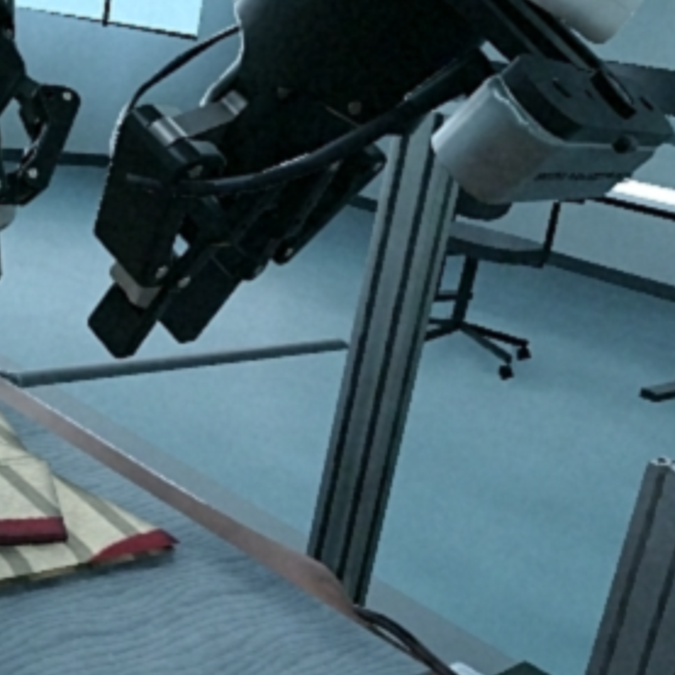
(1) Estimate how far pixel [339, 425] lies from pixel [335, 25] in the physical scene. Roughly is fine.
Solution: around 104 cm
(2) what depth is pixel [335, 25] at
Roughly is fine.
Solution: around 33 cm
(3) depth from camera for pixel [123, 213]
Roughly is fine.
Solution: around 35 cm
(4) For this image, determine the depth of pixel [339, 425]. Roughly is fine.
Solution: around 135 cm
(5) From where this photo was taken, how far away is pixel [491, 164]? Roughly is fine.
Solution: around 28 cm
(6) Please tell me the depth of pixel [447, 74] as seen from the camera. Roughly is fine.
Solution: around 32 cm
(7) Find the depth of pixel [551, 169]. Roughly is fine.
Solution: around 30 cm
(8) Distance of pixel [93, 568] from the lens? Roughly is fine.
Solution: around 41 cm
